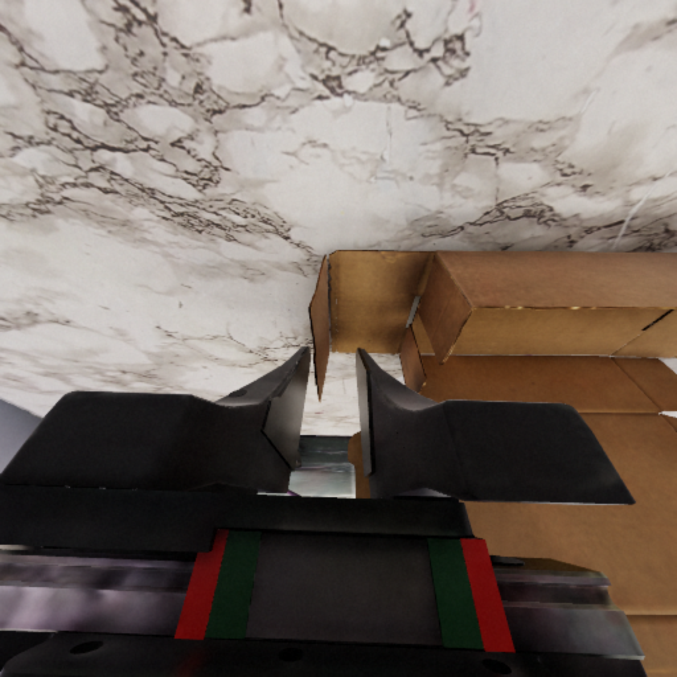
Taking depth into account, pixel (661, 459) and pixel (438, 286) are 17.9 centimetres apart.
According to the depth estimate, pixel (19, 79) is 8.2 centimetres from the camera.
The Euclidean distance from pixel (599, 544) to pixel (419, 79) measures 22.3 centimetres.
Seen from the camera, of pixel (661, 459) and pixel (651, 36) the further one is pixel (661, 459).
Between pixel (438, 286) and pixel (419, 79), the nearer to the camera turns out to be pixel (419, 79).
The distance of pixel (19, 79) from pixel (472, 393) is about 26.9 centimetres.
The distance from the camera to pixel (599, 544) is 11.3 centimetres.
